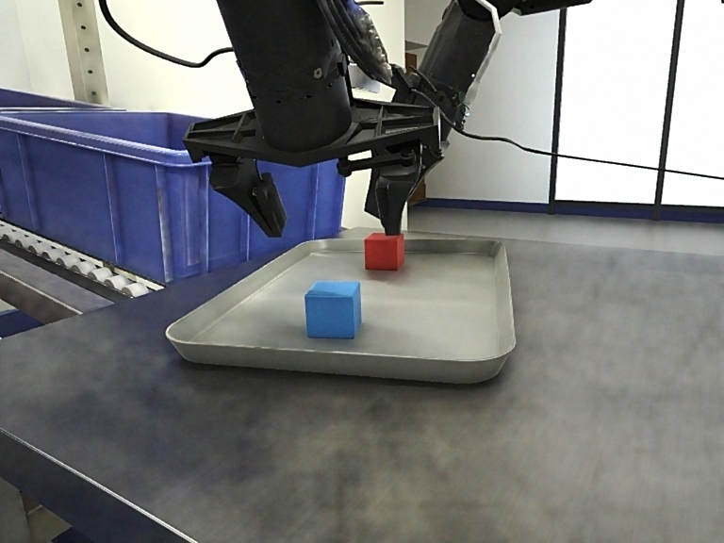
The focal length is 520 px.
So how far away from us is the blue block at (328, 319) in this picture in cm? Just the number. 39.7
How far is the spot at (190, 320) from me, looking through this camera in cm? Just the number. 41.8
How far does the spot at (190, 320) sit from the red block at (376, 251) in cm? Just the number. 23.2
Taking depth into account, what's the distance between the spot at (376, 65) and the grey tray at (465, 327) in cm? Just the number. 22.2
